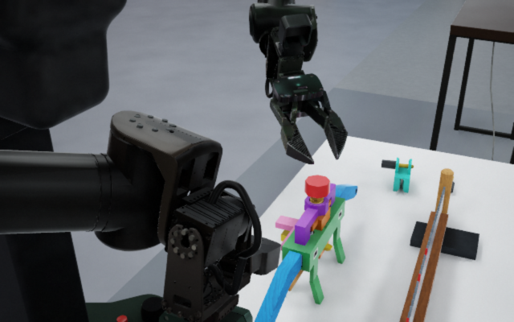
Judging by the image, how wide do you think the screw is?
3.7 centimeters, roughly.

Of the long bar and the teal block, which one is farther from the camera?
The teal block, it's more distant.

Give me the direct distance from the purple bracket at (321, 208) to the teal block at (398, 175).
Estimated: 34.7 centimeters.

